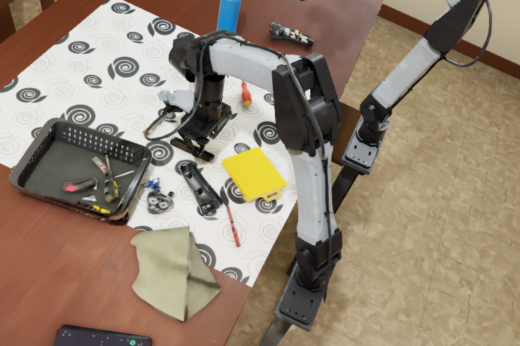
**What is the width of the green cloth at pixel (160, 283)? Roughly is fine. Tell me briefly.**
About 15 centimeters.

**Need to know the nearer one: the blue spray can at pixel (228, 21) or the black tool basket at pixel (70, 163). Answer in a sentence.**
It's the black tool basket.

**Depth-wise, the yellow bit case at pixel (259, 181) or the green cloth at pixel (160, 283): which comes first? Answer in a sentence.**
That would be the green cloth.

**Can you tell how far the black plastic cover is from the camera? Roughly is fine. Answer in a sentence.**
That's 108 centimeters.

